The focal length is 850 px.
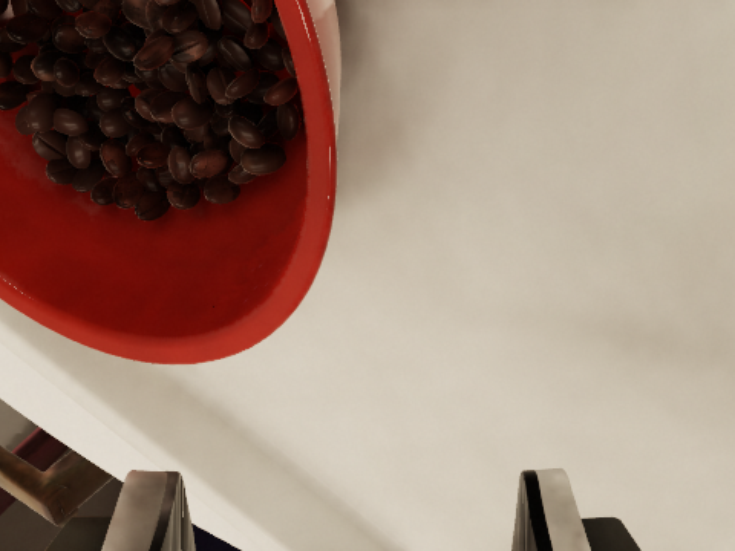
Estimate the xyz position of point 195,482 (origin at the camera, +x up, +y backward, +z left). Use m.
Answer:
(-0.075, -0.309, 0.062)

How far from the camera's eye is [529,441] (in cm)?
25.6

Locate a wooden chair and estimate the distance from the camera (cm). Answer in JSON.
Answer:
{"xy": [65, 485], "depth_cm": 75.7}

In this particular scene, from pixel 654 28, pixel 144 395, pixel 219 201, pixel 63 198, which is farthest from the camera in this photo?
pixel 144 395

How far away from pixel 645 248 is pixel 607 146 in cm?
2.8

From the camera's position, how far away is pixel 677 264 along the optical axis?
20.1 cm

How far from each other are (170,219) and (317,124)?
107mm

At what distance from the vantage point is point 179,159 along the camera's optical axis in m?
0.232

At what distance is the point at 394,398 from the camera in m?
0.274

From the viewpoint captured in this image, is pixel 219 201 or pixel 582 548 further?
pixel 219 201

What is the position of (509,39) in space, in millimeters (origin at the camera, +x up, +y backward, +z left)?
(53, -190, -32)

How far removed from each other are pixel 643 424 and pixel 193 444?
16.3 centimetres

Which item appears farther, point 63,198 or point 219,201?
point 63,198

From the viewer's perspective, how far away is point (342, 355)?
0.274 m

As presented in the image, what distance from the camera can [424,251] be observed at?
0.770 ft

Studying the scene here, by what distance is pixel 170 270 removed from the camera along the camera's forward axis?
0.239 metres

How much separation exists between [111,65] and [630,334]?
152 millimetres

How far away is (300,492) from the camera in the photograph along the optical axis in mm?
315
